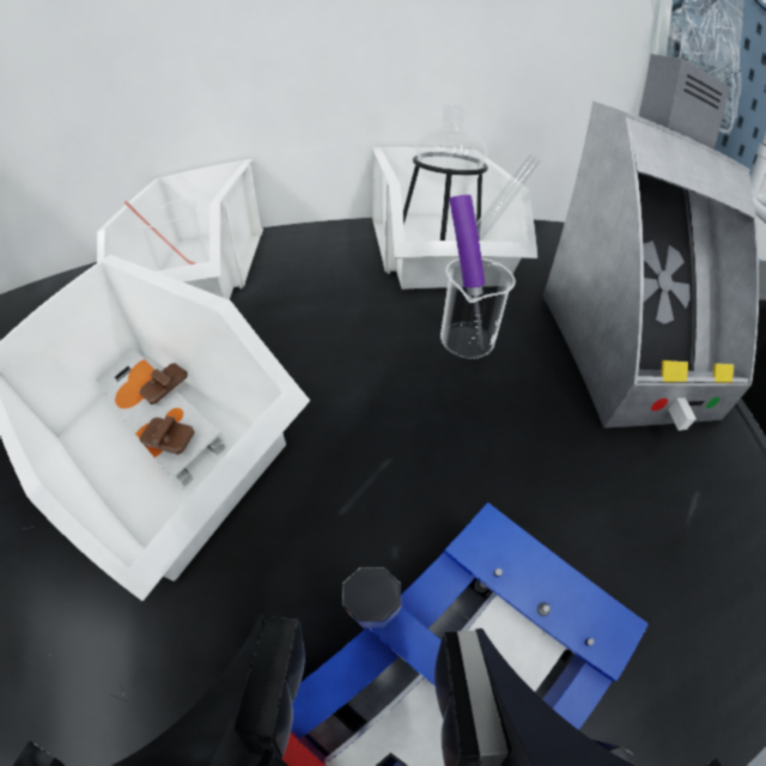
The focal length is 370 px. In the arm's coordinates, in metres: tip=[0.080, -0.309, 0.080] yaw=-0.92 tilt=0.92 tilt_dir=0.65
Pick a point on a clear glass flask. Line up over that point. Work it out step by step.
Clear glass flask: pixel (439, 140)
Where the gripper would land: (372, 647)
Error right in the image ≈ 0.058 m
Error up in the image ≈ 0.371 m
Image right, in the arm's axes = (cos(yaw), sin(yaw)) = (cos(-0.92), sin(-0.92)) = (0.606, -0.796)
Image up, in the arm's axes = (-sin(yaw), cos(yaw)) = (0.796, 0.606)
Move = error right · image right + error up · image up = 0.058 · (0.606, -0.796) + 0.371 · (0.796, 0.606) = (0.330, 0.179) m
New position = tip + move = (0.080, -0.309) + (0.330, 0.179) = (0.410, -0.130) m
Length of the move = √(0.330² + 0.179²) = 0.375 m
Lined up before the move (within 0.02 m)? 0.375 ≥ 0.02, so no
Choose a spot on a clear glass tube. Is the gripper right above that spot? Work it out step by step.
Clear glass tube: pixel (522, 174)
Where the gripper would land: (372, 647)
Error right in the image ≈ 0.143 m
Error up in the image ≈ 0.365 m
Image right, in the arm's axes = (cos(yaw), sin(yaw)) = (cos(-0.92), sin(-0.92)) = (0.606, -0.796)
Image up, in the arm's axes = (-sin(yaw), cos(yaw)) = (0.796, 0.606)
Move = error right · image right + error up · image up = 0.143 · (0.606, -0.796) + 0.365 · (0.796, 0.606) = (0.377, 0.107) m
New position = tip + move = (0.080, -0.309) + (0.377, 0.107) = (0.457, -0.202) m
Length of the move = √(0.377² + 0.107²) = 0.392 m
Lined up (within 0.02 m)? 0.392 ≥ 0.02, so no
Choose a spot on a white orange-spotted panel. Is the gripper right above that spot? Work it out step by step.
White orange-spotted panel: pixel (175, 405)
Where the gripper would land: (372, 647)
Error right in the image ≈ -0.153 m
Error up in the image ≈ 0.151 m
Image right, in the arm's axes = (cos(yaw), sin(yaw)) = (cos(-0.92), sin(-0.92)) = (0.606, -0.796)
Image up, in the arm's axes = (-sin(yaw), cos(yaw)) = (0.796, 0.606)
Move = error right · image right + error up · image up = -0.153 · (0.606, -0.796) + 0.151 · (0.796, 0.606) = (0.027, 0.213) m
New position = tip + move = (0.080, -0.309) + (0.027, 0.213) = (0.107, -0.096) m
Length of the move = √(0.027² + 0.213²) = 0.215 m
Lined up (within 0.02 m)? 0.215 ≥ 0.02, so no
